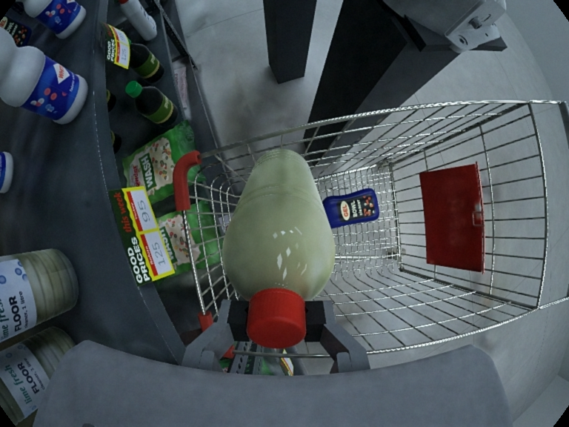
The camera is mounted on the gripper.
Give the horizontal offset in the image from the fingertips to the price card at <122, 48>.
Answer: 24.6 cm to the left
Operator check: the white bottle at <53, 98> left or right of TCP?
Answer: left
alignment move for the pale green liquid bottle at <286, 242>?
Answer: 0.5 cm to the right, then 3.0 cm up
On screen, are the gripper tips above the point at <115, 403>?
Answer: yes
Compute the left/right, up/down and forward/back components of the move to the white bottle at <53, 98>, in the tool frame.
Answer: 24.6 cm to the left, then 14.4 cm up, then 10.4 cm forward
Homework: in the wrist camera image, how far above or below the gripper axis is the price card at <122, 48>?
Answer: 21.1 cm up
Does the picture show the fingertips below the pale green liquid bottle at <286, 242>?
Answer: yes
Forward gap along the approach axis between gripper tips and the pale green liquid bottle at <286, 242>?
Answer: about 2.0 cm
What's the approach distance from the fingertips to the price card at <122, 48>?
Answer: about 25.1 cm
